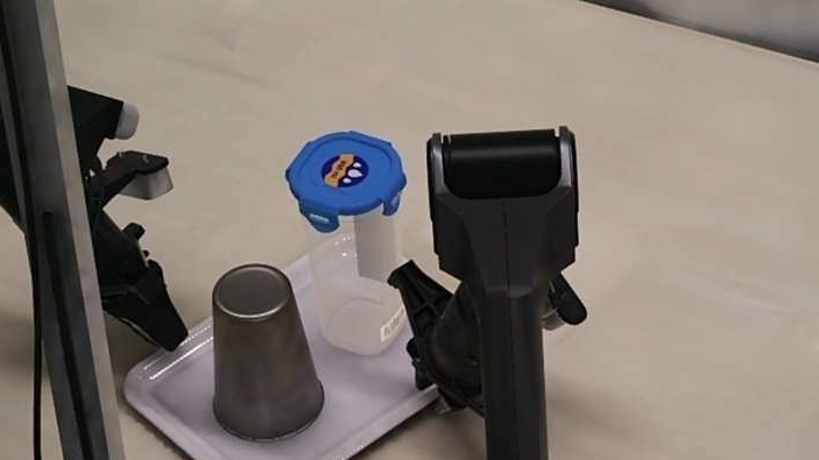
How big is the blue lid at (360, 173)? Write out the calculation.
True size ≈ 8.7 cm
Opposite edges: (292, 193), (401, 162)
Size in pixels = √((401 - 292)² + (193 - 162)²) = 113 px
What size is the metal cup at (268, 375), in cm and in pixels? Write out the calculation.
True size ≈ 14.3 cm
Opposite edges: (268, 265), (268, 442)
Size in pixels = 442 - 265 = 177 px
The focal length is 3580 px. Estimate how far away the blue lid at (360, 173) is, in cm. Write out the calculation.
Distance = focal length × true size / size in pixels = 3580 × 8.7 / 113 = 275.6 cm
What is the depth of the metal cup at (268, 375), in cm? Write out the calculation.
Distance = focal length × true size / size in pixels = 3580 × 14.3 / 177 = 289.2 cm
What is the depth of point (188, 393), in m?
2.814
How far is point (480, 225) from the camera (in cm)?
229.5
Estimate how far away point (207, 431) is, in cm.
278.4
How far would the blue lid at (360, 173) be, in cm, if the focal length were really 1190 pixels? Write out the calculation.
Distance = focal length × true size / size in pixels = 1190 × 8.7 / 113 = 91.6 cm
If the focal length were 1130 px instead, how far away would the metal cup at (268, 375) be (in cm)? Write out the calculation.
Distance = focal length × true size / size in pixels = 1130 × 14.3 / 177 = 91.3 cm
